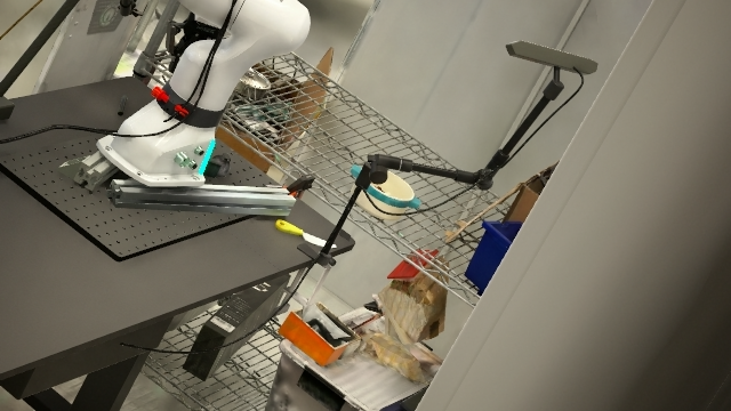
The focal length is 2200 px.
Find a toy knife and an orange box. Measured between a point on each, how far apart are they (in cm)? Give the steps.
Toy knife: pixel (283, 226), depth ≈ 417.4 cm
Orange box: pixel (313, 339), depth ≈ 477.7 cm
Gap across the image ≈ 25.5 cm
Depth gap = 477.7 - 417.4 = 60.3 cm
Total distance = √(gap across the image² + depth gap²) = √(25.5² + 60.3²) = 65.5 cm
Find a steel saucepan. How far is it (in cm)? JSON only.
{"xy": [243, 90], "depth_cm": 475.4}
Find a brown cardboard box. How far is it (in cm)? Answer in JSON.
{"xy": [530, 192], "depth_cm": 450.0}
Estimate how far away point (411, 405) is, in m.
4.750
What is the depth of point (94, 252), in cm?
376.7
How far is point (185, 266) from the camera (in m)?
3.877
